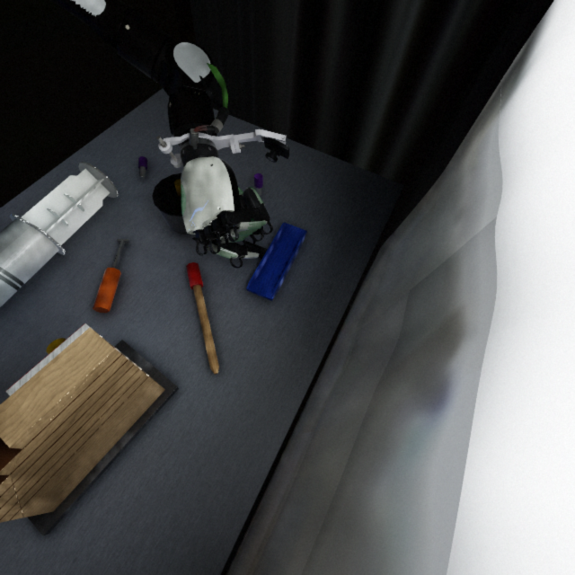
Tell me how far into the scene the upright wooden block at x=68, y=426 sits, measured from the camera. [mm] Answer: 288
Determine whether the tray at x=277, y=267 is positioned farther from the camera than the red-tipped wooden stick at x=211, y=349. Answer: Yes
Work out how far the syringe at x=57, y=218 is from the camera's viewpoint. [mm] Answer: 497
Which is further into the scene, the point at x=36, y=278 or the point at x=89, y=156? Answer: point at x=89, y=156
how about the point at x=363, y=262, is it farther than 1000 mm from the camera Answer: No
What depth would a depth sensor at the camera report for the point at x=249, y=283? [mm] Answer: 499
How far is the point at x=193, y=561 from me, looking through this camera? [mm] Answer: 352
